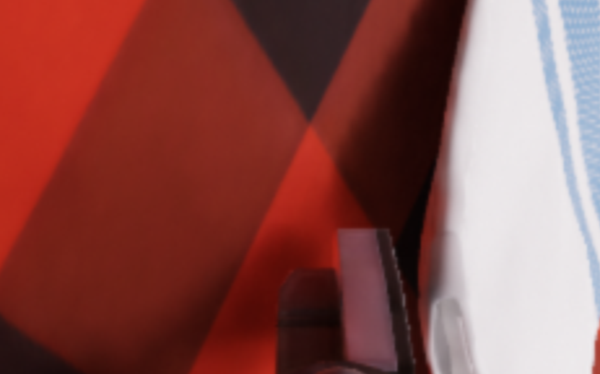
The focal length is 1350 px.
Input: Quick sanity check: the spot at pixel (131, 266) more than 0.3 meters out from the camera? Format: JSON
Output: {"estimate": false}
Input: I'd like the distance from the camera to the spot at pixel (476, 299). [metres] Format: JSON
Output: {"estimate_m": 0.224}
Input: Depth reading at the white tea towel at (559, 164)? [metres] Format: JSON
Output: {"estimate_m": 0.248}
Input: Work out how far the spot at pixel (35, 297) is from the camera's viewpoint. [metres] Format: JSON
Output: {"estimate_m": 0.126}
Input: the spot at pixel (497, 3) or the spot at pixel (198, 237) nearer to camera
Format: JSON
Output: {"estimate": "spot at pixel (198, 237)"}
